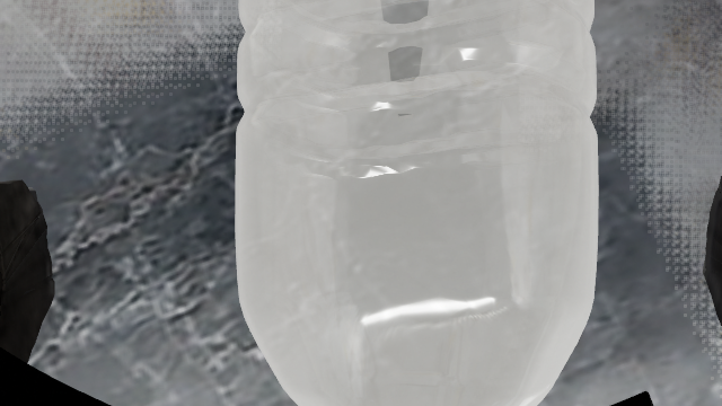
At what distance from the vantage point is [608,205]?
5.37 inches

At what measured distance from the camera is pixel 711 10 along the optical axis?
0.143m

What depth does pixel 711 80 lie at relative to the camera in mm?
141

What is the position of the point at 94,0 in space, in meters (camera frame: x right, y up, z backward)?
(-0.051, 0.039, -0.145)

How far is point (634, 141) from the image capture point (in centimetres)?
13.9

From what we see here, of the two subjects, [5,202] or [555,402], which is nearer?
[5,202]

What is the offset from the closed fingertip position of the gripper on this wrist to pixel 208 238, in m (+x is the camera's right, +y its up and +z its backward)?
(-0.027, -0.001, -0.042)

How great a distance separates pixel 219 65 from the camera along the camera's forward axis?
0.467ft

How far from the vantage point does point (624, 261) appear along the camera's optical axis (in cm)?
13.5

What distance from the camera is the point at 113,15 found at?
14.4 cm

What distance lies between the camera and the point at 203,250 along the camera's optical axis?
136 mm

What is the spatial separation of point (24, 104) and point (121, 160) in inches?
0.85

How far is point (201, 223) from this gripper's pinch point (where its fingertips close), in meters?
0.051

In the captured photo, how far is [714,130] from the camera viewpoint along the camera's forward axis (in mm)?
139

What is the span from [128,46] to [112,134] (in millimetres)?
17

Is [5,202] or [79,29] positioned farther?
[79,29]

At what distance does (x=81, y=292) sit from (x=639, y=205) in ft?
0.330

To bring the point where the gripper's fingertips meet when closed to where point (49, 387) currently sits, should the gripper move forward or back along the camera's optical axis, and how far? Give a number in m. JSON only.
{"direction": "back", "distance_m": 0.078}

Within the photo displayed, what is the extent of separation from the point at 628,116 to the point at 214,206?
0.253 feet

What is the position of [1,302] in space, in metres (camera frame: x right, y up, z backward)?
(-0.040, -0.011, -0.084)

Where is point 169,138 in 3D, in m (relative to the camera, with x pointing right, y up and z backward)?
(-0.035, 0.012, -0.140)

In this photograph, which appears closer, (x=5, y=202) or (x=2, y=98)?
(x=5, y=202)

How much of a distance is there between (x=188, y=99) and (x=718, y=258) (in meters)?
0.093

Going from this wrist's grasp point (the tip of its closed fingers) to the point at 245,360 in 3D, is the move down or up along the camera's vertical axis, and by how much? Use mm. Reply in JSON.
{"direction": "down", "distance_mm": 22}

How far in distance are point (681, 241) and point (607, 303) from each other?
18 mm
